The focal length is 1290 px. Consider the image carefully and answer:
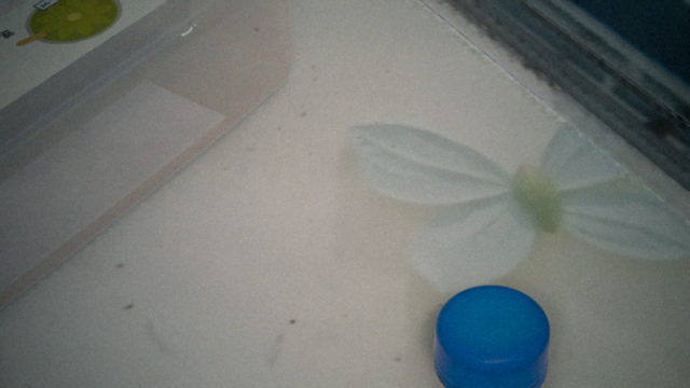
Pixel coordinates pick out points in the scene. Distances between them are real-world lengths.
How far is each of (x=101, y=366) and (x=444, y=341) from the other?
93mm

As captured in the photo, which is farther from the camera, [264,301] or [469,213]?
[469,213]

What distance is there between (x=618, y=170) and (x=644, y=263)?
42mm

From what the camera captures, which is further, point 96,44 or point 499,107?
point 499,107

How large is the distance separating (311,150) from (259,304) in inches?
2.77

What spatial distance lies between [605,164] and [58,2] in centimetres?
17.4

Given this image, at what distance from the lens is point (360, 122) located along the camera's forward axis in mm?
425

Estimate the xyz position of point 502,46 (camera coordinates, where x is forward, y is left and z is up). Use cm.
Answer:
(47.2, -5.8, 5.4)

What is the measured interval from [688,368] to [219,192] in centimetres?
15.0

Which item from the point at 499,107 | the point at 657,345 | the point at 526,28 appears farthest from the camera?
the point at 526,28

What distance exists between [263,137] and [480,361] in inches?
5.12

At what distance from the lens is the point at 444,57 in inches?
17.78

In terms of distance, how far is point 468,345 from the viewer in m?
0.325

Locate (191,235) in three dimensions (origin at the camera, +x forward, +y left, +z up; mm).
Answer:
(385, 46, -12)

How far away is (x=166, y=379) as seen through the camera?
0.342m

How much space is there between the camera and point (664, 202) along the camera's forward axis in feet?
1.276

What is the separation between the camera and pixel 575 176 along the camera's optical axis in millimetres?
400

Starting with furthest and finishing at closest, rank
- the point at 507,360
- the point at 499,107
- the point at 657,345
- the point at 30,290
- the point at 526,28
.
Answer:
the point at 526,28 → the point at 499,107 → the point at 30,290 → the point at 657,345 → the point at 507,360

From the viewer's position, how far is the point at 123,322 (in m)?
0.358

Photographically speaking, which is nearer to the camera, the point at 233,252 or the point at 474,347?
the point at 474,347

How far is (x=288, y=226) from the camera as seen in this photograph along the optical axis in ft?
1.268

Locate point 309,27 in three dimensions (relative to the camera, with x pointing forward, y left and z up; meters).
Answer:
(0.469, 0.013, 0.061)

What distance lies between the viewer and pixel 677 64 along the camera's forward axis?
0.493m
